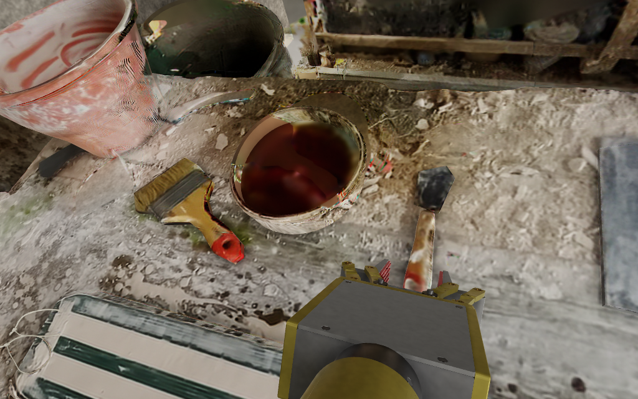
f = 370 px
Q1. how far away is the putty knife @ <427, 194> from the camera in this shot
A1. About 47.7 centimetres

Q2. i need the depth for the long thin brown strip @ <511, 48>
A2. About 151.8 centimetres

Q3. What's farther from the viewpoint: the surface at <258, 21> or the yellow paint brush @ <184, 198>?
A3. The surface at <258, 21>

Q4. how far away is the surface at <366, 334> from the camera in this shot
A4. About 17.6 centimetres

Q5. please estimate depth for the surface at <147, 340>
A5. About 43.3 centimetres

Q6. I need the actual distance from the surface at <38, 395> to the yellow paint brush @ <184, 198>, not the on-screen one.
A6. About 28.3 centimetres

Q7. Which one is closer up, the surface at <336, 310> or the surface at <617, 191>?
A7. The surface at <336, 310>

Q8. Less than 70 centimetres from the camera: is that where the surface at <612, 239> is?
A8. Yes

